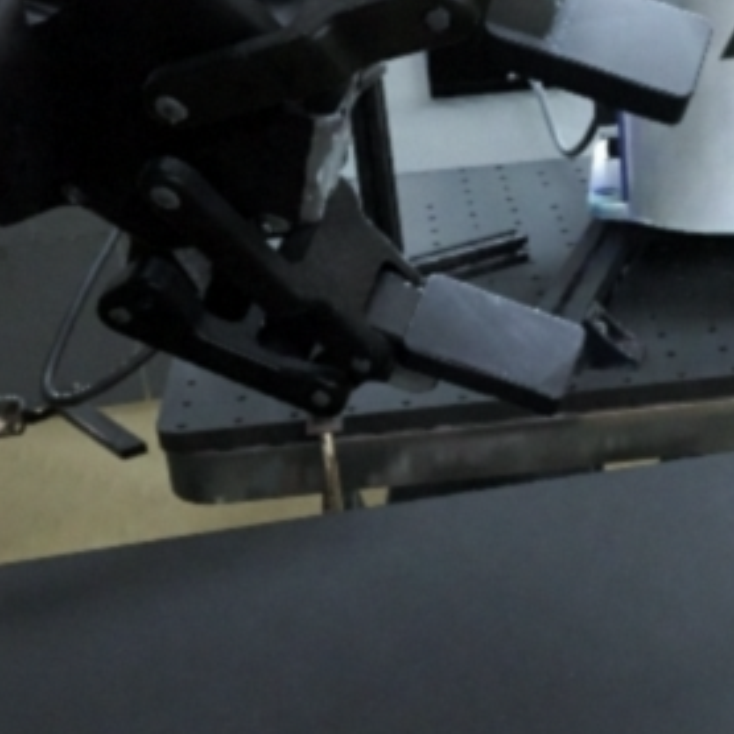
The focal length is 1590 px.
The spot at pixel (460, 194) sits 121.3 centimeters from the camera.
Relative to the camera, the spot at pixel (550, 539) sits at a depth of 74.2 centimeters.
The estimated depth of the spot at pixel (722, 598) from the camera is 67.7 centimeters.
